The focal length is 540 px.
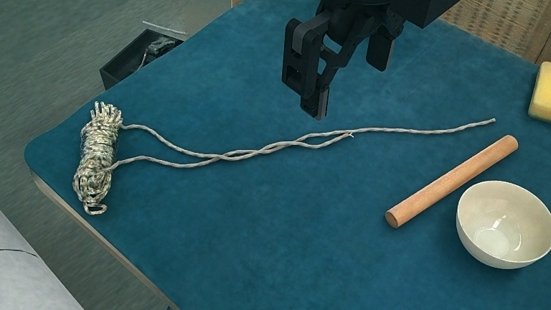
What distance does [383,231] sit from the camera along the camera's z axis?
72.8cm

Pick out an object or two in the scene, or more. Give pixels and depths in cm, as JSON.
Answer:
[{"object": "rope", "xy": [102, 135], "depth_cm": 77.2}, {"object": "wooden stick", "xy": [426, 195], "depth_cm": 73.5}, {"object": "white bowl", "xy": [483, 213], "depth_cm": 73.2}]

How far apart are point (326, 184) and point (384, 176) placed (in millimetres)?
86

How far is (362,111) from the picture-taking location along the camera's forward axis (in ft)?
2.838

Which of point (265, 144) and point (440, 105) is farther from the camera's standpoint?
point (440, 105)

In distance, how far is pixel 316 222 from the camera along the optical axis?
735 millimetres

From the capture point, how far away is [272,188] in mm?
769

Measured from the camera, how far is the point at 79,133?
0.825 metres

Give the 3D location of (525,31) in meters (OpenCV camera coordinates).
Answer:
(0.566, -0.278, 1.233)

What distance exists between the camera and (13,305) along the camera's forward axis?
253 millimetres

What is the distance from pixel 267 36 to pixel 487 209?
1.572 feet

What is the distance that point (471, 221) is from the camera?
727 mm

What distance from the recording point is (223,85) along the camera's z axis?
89.5 cm

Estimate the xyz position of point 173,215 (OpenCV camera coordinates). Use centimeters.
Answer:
(-13.8, 8.2, 73.7)

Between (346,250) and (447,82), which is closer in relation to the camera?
(346,250)

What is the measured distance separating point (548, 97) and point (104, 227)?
687 mm

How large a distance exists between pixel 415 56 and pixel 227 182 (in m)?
0.416

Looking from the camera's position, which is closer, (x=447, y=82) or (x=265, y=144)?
(x=265, y=144)
